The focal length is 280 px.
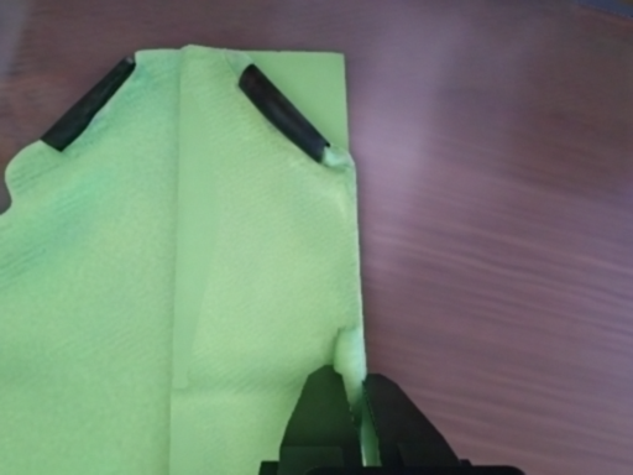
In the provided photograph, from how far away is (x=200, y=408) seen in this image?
0.104m

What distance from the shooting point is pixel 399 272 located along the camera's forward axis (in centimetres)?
12.3

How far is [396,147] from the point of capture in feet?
0.425

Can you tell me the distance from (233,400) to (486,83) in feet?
0.595

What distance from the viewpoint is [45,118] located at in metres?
0.120

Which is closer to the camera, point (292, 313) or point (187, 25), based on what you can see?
point (292, 313)

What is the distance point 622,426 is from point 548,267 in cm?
7.4

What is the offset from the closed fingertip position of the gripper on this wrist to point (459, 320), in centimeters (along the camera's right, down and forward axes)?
(5.1, -1.8, 2.4)

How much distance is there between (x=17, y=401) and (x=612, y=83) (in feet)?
0.987

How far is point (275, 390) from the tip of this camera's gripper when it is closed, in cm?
2.8

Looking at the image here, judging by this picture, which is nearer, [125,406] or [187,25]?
[125,406]

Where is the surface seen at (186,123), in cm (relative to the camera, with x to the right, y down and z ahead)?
(-5.6, -4.9, 11.9)

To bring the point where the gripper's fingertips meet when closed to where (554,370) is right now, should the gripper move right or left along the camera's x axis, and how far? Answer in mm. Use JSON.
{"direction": "right", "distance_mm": 93}

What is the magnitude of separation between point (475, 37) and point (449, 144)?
0.059 metres

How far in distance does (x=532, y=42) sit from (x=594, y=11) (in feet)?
0.135

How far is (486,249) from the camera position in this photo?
12.7 cm

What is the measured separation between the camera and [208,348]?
108 mm

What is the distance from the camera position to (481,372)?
0.395ft

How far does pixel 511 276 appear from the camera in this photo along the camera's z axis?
0.414ft

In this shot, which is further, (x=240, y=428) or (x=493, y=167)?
(x=493, y=167)

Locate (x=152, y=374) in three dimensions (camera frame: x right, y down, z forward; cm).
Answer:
(-6.5, 5.4, 11.0)

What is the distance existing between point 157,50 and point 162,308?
0.111m

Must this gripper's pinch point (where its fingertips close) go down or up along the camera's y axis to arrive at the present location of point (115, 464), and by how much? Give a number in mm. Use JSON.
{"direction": "down", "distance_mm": 31}

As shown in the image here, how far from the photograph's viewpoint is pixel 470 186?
13.0 cm

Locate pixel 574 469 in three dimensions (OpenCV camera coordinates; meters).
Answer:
(0.110, 0.099, 0.118)
